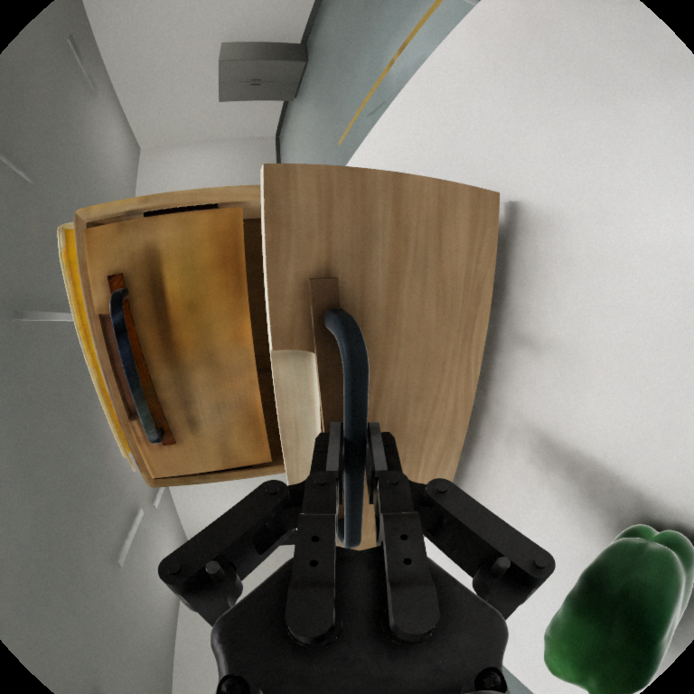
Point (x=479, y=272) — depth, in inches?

6.8 in.

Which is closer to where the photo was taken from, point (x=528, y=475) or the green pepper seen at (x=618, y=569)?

The green pepper seen at (x=618, y=569).

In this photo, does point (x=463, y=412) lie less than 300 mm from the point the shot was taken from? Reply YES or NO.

YES.

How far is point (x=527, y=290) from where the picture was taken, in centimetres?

17.2 cm.

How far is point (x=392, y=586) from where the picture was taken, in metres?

0.065 m.

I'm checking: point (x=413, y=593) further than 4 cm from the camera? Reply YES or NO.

YES.

